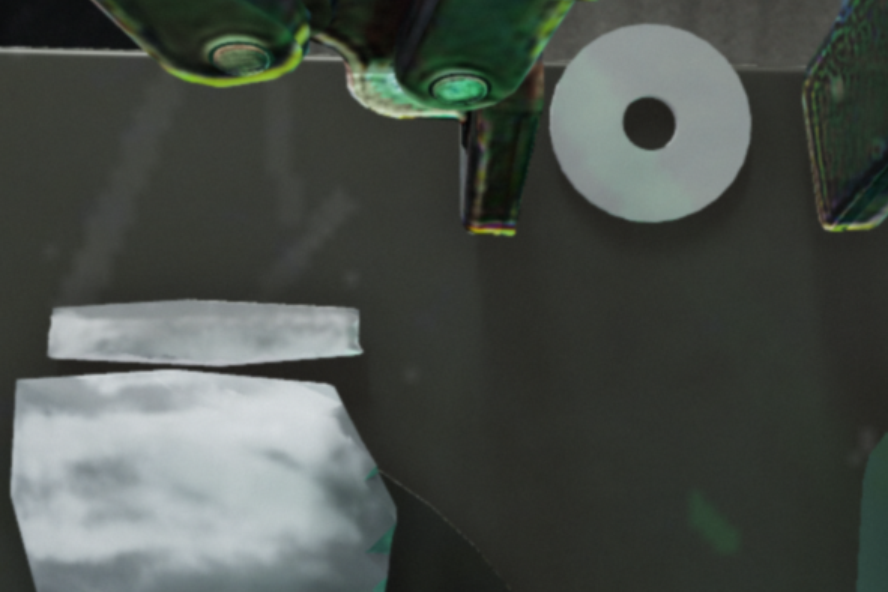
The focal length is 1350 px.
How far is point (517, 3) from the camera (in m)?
0.11
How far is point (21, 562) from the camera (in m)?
0.18
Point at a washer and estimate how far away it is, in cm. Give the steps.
Location: (631, 184)
Opposite edges: (550, 123), (751, 123)
Span in pixels = 751 - 550 = 201 px
Physical span ≈ 2.5 cm
Depth = focal length * physical span / span in pixels = 1350 * 2.5 / 201 = 16.8 cm
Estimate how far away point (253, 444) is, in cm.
16.7
